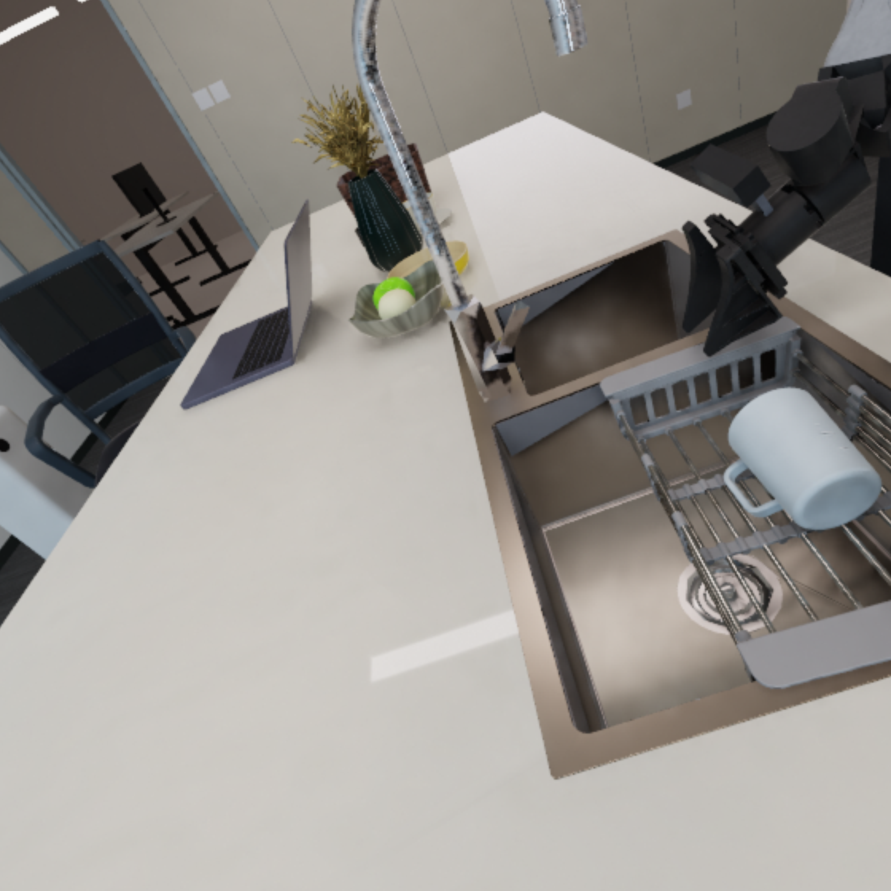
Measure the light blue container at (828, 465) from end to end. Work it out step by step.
Actual size ≈ 10.6 cm
Endpoints: (746, 508), (839, 429)
Size in pixels = √((839 − 746)² + (508 − 429)²) = 122 px
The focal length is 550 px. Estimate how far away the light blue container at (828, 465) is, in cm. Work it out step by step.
Depth = focal length × actual size / size in pixels = 550 × 10.6 / 122 = 47.8 cm
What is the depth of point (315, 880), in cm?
36.4
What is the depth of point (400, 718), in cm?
43.1
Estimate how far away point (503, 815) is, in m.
0.354
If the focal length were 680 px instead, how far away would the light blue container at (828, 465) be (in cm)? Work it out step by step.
Depth = focal length × actual size / size in pixels = 680 × 10.6 / 122 = 59.1 cm
